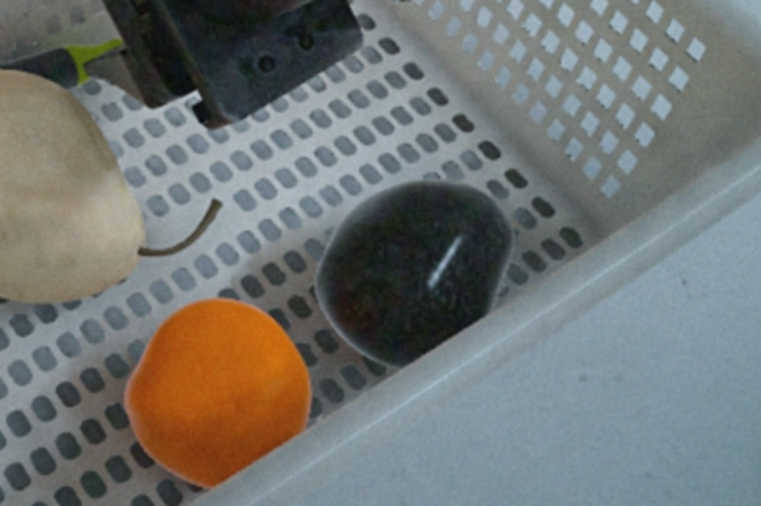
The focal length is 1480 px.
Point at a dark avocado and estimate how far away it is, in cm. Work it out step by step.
Position in the image: (443, 272)
Opposite edges: (328, 319), (502, 209)
Size in pixels = sqrt((502 - 328)^2 + (319 - 209)^2) = 206 px
True size ≈ 7.1 cm
Depth = focal length * true size / size in pixels = 1480 * 7.1 / 206 = 51.0 cm
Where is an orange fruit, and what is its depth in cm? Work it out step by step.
Position in the image: (206, 400)
Opposite edges: (136, 436), (290, 339)
Size in pixels = sqrt((290 - 136)^2 + (436 - 339)^2) = 182 px
True size ≈ 5.7 cm
Depth = focal length * true size / size in pixels = 1480 * 5.7 / 182 = 46.4 cm
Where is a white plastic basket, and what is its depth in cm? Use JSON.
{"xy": [754, 138], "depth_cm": 46.8}
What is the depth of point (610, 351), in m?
0.531
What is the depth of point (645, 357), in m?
0.530
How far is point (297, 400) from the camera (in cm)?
46.1
